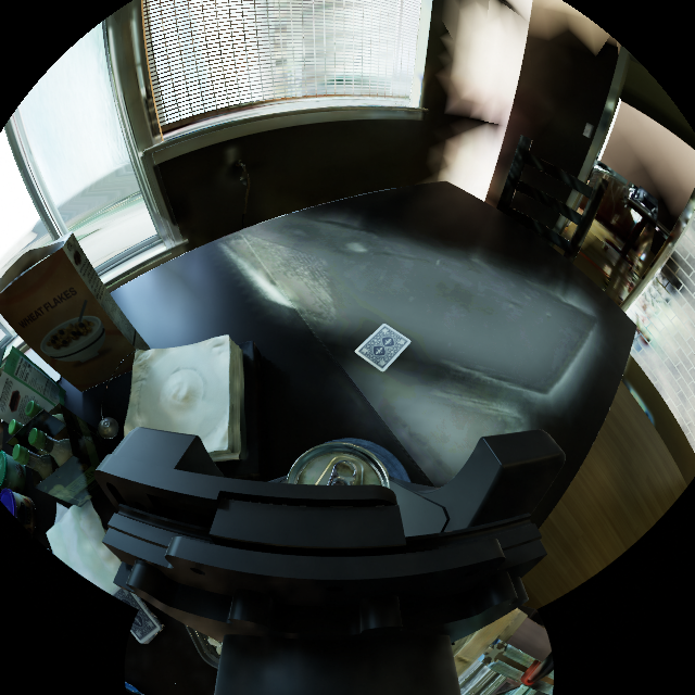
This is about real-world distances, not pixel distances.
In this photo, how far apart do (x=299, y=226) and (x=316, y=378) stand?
0.483 meters

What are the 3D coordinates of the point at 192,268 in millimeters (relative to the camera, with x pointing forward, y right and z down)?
(618, -390, -199)

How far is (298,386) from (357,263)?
335 mm

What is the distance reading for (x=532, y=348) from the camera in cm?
50.5

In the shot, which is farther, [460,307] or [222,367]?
[460,307]

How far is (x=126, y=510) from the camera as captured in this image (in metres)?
0.036

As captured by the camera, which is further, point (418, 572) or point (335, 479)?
point (335, 479)

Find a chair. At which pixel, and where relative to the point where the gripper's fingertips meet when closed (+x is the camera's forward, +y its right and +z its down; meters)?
(521, 153), offset (0.628, 0.700, -0.850)

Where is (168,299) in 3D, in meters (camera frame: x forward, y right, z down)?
(0.554, -0.413, -0.112)

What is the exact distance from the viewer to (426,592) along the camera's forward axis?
0.031 meters

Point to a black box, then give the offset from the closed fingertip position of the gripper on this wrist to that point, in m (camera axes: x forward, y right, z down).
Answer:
(253,419), offset (0.217, -0.124, 0.022)

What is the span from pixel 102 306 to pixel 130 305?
10.82 inches

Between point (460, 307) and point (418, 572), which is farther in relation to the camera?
point (460, 307)

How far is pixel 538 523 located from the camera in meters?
0.305

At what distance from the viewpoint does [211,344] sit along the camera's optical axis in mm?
378

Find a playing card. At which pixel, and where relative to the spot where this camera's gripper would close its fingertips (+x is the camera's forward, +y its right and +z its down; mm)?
[381, 346], offset (340, 67, -79)

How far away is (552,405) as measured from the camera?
42.7 cm

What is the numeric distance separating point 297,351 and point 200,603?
1.506ft

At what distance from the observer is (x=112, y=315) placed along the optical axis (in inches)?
13.59

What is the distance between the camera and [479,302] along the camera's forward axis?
1.885 feet
